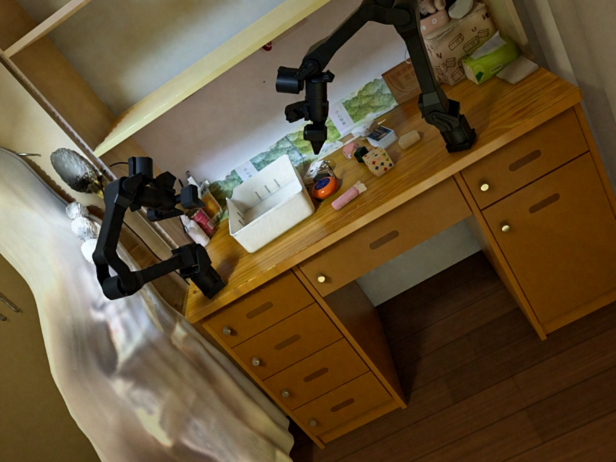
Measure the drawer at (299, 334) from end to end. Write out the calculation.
True size ≈ 30.3 cm
Edge pixels: (247, 365), (330, 317)
Size in pixels = √((330 - 247)² + (365 - 317)²) = 96 px
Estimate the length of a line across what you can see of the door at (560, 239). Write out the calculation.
True size ≈ 31.5 cm
Edge pixels: (510, 266), (612, 212)
Size in pixels = √((612 - 510)² + (266 - 212)²) = 115 px
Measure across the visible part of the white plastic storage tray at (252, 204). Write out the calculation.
True size ≈ 26.0 cm
Edge pixels: (229, 229), (302, 181)
Size in pixels = √((302 - 229)² + (229 - 181)²) = 87 px
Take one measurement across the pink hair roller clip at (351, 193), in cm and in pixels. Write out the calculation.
True size ≈ 10.6 cm
Edge pixels: (334, 208), (363, 184)
Size in pixels = √((363 - 334)² + (208 - 184)²) = 38 px
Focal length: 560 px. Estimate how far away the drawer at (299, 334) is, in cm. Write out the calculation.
Distance from the camera = focal length × true size / size in pixels = 560 × 30.3 / 96 = 176.8 cm
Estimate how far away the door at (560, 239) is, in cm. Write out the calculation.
Distance from the camera = focal length × true size / size in pixels = 560 × 31.5 / 115 = 153.4 cm
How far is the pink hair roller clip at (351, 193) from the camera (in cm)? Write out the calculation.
Distance from the camera = focal length × true size / size in pixels = 560 × 10.6 / 38 = 156.2 cm
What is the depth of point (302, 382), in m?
1.80
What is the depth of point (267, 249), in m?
1.65
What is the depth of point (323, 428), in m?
1.92
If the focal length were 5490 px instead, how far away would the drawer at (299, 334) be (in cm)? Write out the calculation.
Distance from the camera = focal length × true size / size in pixels = 5490 × 30.3 / 96 = 1732.8 cm
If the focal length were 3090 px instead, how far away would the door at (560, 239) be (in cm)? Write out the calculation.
Distance from the camera = focal length × true size / size in pixels = 3090 × 31.5 / 115 = 846.4 cm
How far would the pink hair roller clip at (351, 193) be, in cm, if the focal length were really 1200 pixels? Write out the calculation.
Distance from the camera = focal length × true size / size in pixels = 1200 × 10.6 / 38 = 334.7 cm
